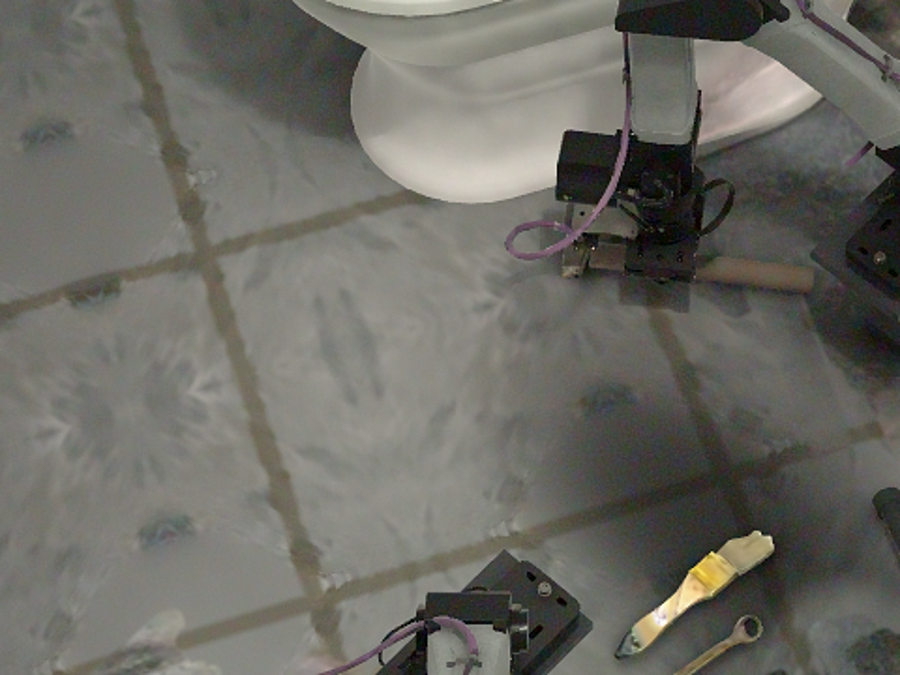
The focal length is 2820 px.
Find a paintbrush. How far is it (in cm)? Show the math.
Pixel: (747, 550)
Edges: (617, 648), (763, 536)
Size in pixels = √((763 − 617)² + (648 − 536)²) = 184 px
Real size ≈ 17.7 cm
Distance from the camera = focal length × real size / size in pixels = 2820 × 17.7 / 184 = 271.3 cm
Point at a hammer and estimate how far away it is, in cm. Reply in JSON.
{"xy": [704, 270], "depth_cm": 278.1}
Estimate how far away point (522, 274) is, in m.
2.80
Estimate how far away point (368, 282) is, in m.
2.80
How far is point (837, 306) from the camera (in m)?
2.79
